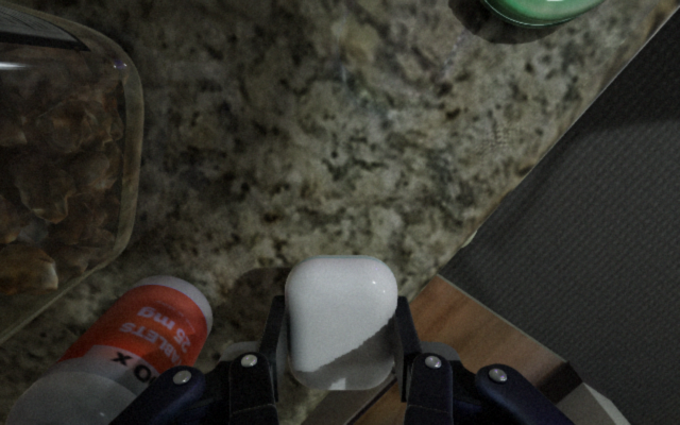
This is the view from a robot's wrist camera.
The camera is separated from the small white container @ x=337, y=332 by 0.145 m.
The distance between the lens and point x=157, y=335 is 0.168 m.
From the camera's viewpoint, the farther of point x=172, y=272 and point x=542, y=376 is point x=542, y=376.
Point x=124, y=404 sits 0.137 m from the camera.
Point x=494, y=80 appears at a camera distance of 0.174 m.
